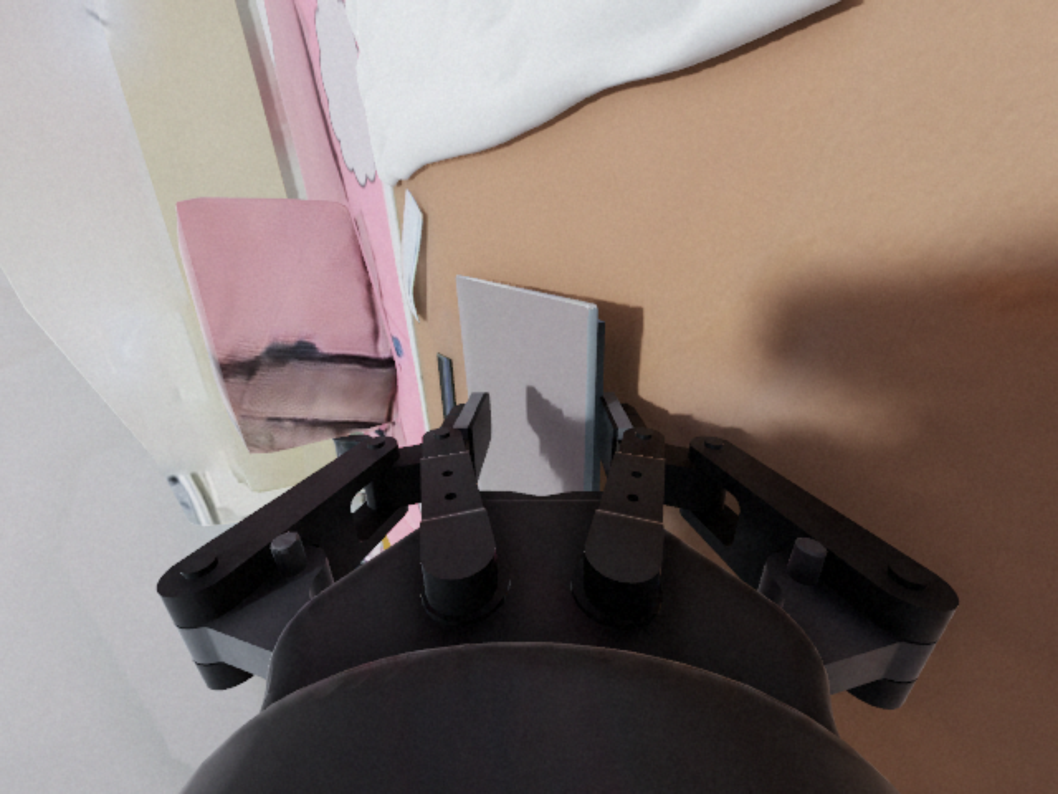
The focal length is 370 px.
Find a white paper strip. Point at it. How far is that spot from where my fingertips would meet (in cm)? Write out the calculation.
Where the fingertips would meet: pixel (542, 417), depth ≈ 15.4 cm
White paper strip: pixel (414, 234), depth ≈ 32.8 cm
Ahead = object depth − fingertip depth = 32.8 − 15.4 = 17.4 cm
Right of the fingertips ≈ -10.8 cm
Down from the fingertips ≈ -15.4 cm
Distance = √(ahead² + right² + down²) = √(17.4² + (-10.8)² + (-15.4)²) = 25.6 cm
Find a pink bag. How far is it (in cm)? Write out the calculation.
Pixel: (285, 392)
Edges: (257, 198), (324, 439)
Apparent size = √((324 − 257)² + (439 − 198)²) = 250 px
Physical size ≈ 33.2 cm
Depth = focal length × physical size ÷ apparent size = 370 × 33.2 ÷ 250 = 49.1 cm
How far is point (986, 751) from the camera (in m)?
0.086
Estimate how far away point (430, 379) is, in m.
0.425
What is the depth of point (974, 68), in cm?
6.5
